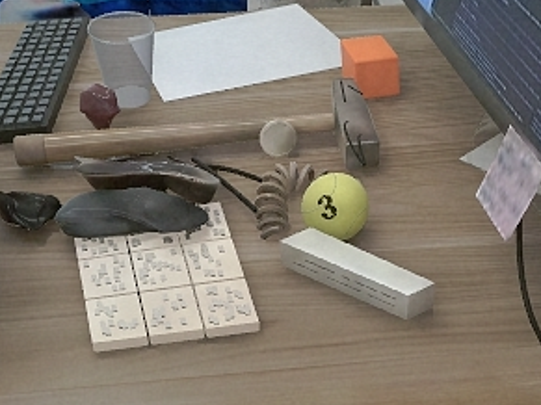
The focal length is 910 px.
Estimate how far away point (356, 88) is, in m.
1.094
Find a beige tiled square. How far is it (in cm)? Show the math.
Pixel: (108, 270)
Endpoints: (83, 293), (241, 265)
Apparent size = sqrt((241 - 83)^2 + (293 - 265)^2) = 160 px
Physical size: about 14.7 cm
Depth = focal length * physical size / apparent size = 910 * 14.7 / 160 = 83.6 cm
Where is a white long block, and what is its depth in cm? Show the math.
Pixel: (337, 255)
Endpoints: (281, 239), (433, 307)
Apparent size = sqrt((433 - 281)^2 + (307 - 239)^2) = 167 px
Physical size: about 15.4 cm
Depth = focal length * physical size / apparent size = 910 * 15.4 / 167 = 83.9 cm
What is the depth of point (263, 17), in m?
1.345
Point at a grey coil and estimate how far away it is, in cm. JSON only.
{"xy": [279, 175], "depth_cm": 96.4}
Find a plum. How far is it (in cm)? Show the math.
Pixel: (93, 101)
Endpoints: (87, 117), (114, 93)
Apparent size = sqrt((114 - 87)^2 + (117 - 93)^2) = 36 px
Physical size: about 4.2 cm
Depth = focal length * physical size / apparent size = 910 * 4.2 / 36 = 106.2 cm
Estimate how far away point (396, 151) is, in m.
1.048
